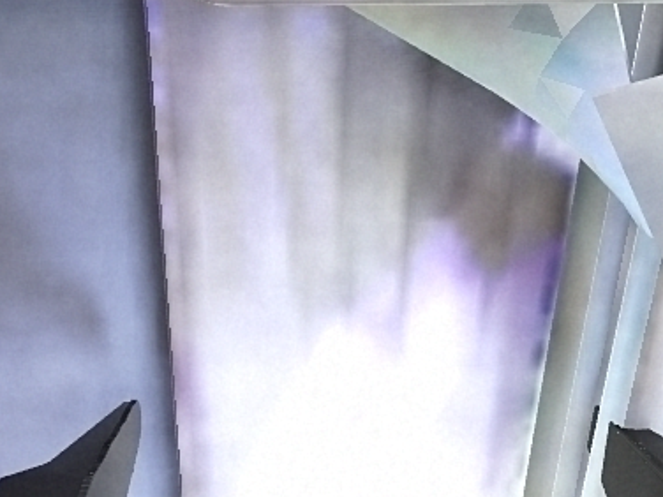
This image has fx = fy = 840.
Distance from camera to the spot at pixel (648,358): does it exceed 0.07 m?
Answer: Yes.
For my depth test, please say which of the spot at pixel (446,44) and the spot at pixel (441,168) is the farther object.
Answer: The spot at pixel (441,168).
Tell me the distance from the viewpoint to the spot at pixel (210,358).
Answer: Around 0.155 m.
In three-dimensional space, how far apart are the spot at pixel (648,358) and the spot at pixel (397,20)?
Answer: Around 0.063 m.
